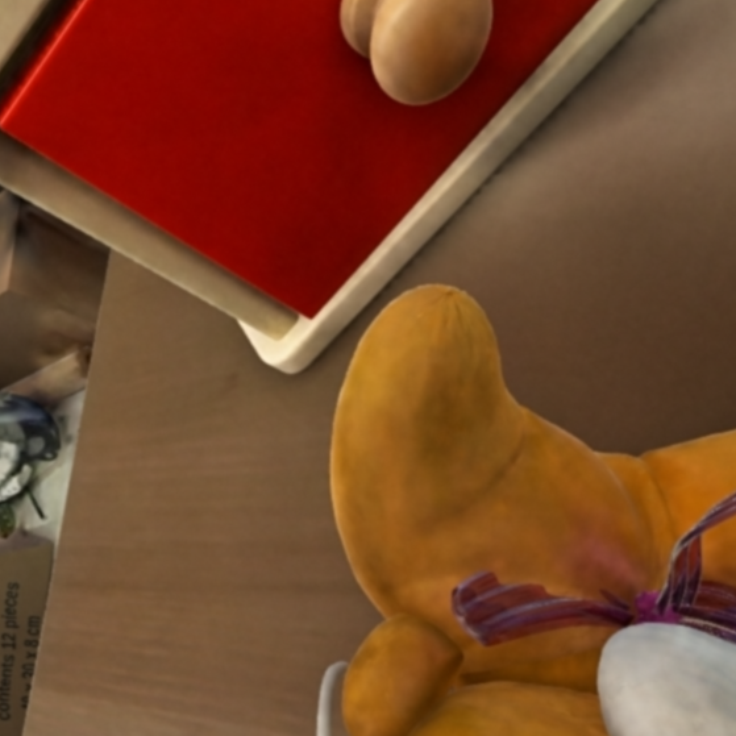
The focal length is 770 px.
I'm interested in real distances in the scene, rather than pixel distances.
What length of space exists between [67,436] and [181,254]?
1.464 meters

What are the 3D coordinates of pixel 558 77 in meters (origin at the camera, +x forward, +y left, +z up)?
(0.177, -0.041, 0.062)

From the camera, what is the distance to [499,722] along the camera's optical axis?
0.061 m

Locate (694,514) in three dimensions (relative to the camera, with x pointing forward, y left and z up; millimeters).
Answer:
(81, -33, -15)

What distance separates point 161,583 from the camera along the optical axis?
0.202m

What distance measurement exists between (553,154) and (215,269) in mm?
79

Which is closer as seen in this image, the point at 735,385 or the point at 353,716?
the point at 353,716

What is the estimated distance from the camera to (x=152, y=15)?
0.408 feet

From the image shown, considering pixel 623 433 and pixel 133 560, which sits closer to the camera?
pixel 623 433

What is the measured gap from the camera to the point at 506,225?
18.0 cm

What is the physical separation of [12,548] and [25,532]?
0.048 meters

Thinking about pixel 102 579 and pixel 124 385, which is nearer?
pixel 102 579

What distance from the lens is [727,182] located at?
0.509ft

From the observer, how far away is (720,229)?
0.153 metres

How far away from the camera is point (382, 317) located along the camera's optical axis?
0.228 ft

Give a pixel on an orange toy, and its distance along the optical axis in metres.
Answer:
(606, 727), 0.060 metres

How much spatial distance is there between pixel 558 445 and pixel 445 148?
0.389 ft

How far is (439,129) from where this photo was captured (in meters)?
0.173
